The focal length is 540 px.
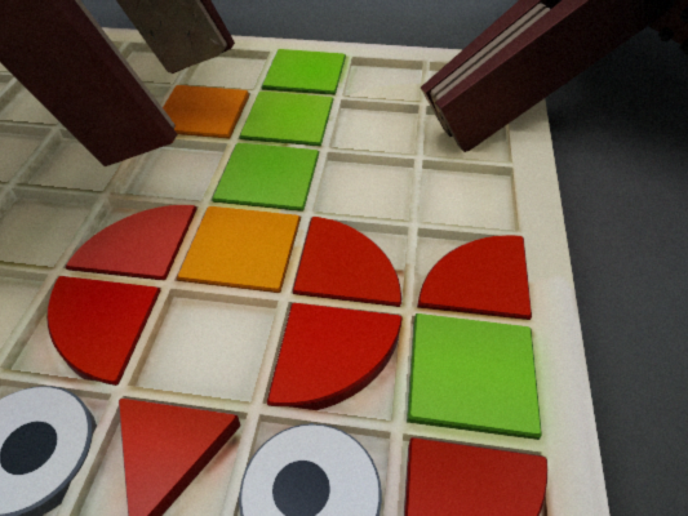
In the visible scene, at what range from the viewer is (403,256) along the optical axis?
0.467 ft

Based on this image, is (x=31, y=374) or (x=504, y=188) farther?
(x=504, y=188)

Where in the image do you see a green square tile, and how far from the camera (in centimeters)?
(482, 378), 11.4 centimeters

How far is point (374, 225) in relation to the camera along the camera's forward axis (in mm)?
146

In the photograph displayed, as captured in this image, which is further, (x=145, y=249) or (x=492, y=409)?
(x=145, y=249)

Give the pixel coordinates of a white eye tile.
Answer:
(40,467)

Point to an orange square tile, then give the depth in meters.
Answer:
(212, 116), 0.175 meters

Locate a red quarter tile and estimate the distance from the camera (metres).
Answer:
(309, 360), 0.116 metres

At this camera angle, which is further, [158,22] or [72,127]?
[158,22]

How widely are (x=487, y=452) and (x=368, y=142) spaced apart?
0.104 meters

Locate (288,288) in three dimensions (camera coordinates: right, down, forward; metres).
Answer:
(-0.013, 0.007, 0.131)

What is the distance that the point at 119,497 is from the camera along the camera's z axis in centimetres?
10.2

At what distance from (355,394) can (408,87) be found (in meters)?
0.122

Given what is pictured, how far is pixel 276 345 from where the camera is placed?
0.395 feet

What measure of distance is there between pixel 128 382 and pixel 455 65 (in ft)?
0.398

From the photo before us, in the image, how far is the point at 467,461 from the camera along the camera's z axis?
103 millimetres

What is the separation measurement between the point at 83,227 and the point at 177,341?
0.149ft

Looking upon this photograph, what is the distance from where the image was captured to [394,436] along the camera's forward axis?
10.7cm

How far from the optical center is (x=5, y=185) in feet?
0.506

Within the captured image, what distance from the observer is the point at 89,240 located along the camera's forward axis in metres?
0.139

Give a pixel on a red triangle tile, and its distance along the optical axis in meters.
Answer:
[152, 471], 0.101 meters

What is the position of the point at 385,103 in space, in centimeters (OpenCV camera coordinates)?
(1.4, -5.2, 18.3)
